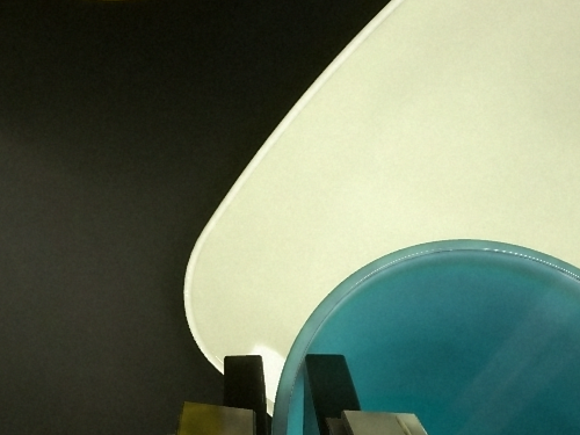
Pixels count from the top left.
Q: Which one's nearer, the spot at (531, 333) or the spot at (307, 188)?
[A] the spot at (531, 333)
[B] the spot at (307, 188)
A: [A]
Q: camera distance: the spot at (476, 427) less than the spot at (140, 220)?
[A] No
[B] Yes
A: [B]
Q: Depth reading at the spot at (375, 255)?
[A] 32 centimeters
[B] 267 centimeters
[C] 65 centimeters
[D] 132 centimeters
A: [A]
Q: How far away from the viewer does the spot at (321, 241) sit?
[A] 10 centimeters
[B] 32 centimeters
[C] 18 centimeters
[D] 5 centimeters
A: [B]
Q: Determine whether the spot at (507, 107) is located at a distance greater than 20 centimeters from the camera.
[A] Yes
[B] No
A: [A]
